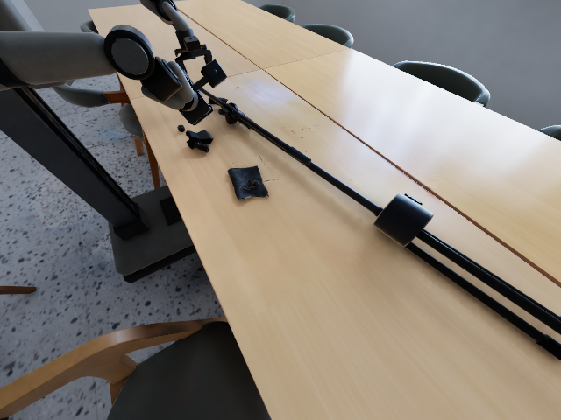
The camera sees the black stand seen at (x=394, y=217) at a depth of 42.0cm.
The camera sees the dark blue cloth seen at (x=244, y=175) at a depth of 58.3cm.
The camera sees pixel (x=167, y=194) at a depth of 126.8cm.
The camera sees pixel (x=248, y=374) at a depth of 57.1cm.
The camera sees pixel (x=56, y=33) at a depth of 29.0cm.
